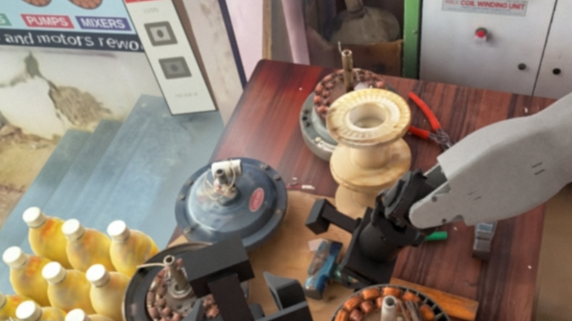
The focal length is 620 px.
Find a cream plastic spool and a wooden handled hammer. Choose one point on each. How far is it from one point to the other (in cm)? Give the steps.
Cream plastic spool: pixel (371, 166), depth ≈ 93.4 cm
Wooden handled hammer: pixel (314, 287), depth ≈ 92.5 cm
Gap in the image plane ≈ 20.3 cm
Depth gap = 93.4 - 92.5 = 0.9 cm
Distance = √(gap in the image plane² + depth gap²) = √(20.3² + 0.9²) = 20.3 cm
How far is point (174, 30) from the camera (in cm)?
206.6
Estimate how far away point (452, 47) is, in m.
1.551
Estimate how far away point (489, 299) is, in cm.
93.0
